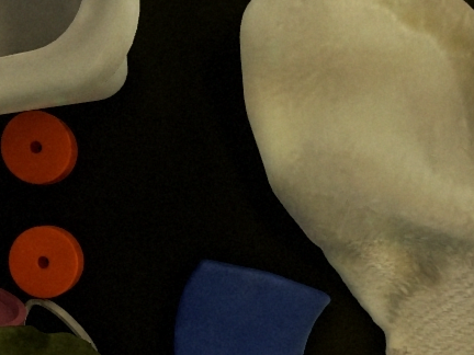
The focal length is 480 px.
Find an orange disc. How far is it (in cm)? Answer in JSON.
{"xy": [23, 153], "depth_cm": 23.0}
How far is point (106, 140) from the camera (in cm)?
24.0
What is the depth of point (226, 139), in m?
0.241
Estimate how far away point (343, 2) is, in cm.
21.0
